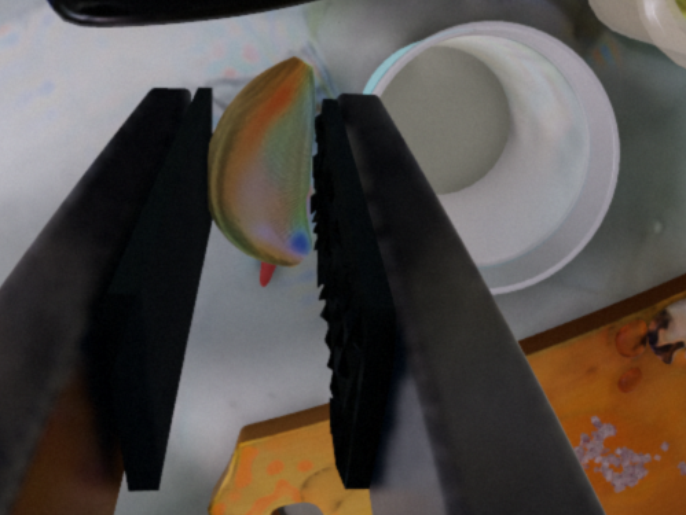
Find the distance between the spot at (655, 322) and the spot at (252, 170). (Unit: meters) 0.21 m
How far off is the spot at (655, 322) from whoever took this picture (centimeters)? 24 cm
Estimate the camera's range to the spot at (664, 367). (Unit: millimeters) 254 mm
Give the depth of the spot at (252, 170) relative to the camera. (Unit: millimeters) 83 mm
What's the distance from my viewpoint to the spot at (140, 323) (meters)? 0.04 m
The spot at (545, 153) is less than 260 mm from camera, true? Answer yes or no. yes
